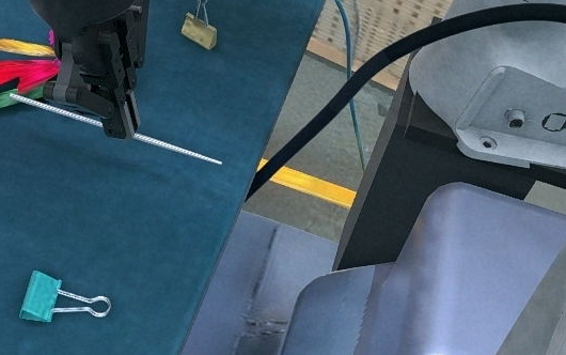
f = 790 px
1. How far off is the pale yellow binder clip near <188, 30> from whoever took this picture? Round it. Reply in plain English.
It's roughly 74 cm from the lens.
2. Is the teal binder clip near <44, 310> more remote from the camera than the thin rod near <26, 101>? True or false?
false
3. What's the camera depth reading for point <179, 61>? Round it. Reply in plain English.
The depth is 73 cm.
4. Which is the more faraway one, point <536, 234> or point <154, 40>? Reply in plain English.
Probably point <154, 40>.
